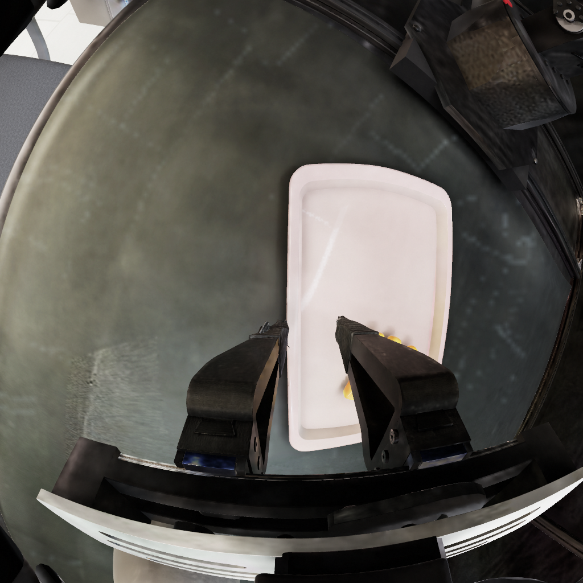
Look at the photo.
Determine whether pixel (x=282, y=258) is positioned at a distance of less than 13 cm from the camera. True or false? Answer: False
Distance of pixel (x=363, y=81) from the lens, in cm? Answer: 18.7 cm
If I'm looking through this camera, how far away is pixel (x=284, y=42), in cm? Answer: 16.4 cm
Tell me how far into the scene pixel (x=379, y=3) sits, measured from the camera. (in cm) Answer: 18.0 cm
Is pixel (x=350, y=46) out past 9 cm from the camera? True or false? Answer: True
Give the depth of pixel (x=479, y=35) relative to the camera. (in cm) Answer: 12.6 cm
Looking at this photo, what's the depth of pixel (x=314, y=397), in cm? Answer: 20.7 cm
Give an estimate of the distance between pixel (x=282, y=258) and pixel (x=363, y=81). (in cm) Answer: 16.7 cm
